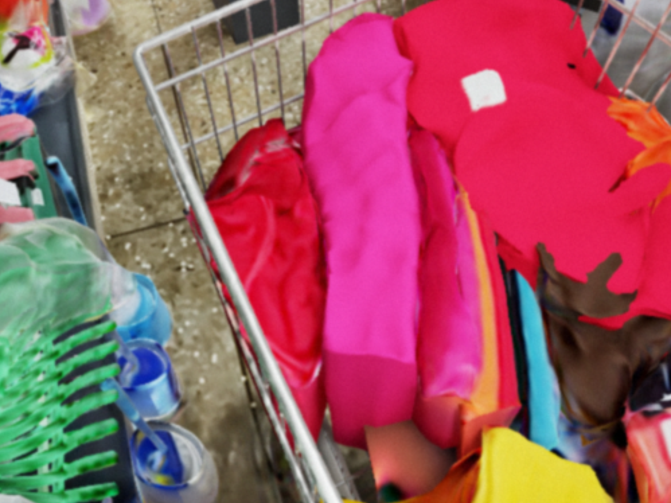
The depth of the dark brown cloth at (599, 355) is 24.6 inches.
Relative to the camera, the surface at (492, 195) sits at a depth of 25.8 inches.
Between the surface at (2, 123) and the surface at (444, 39), the more distant from the lens is the surface at (2, 123).
Measured from the camera, the surface at (336, 276) is 23.9 inches away.
The camera is separated from the surface at (634, 437) by 23.5 inches.
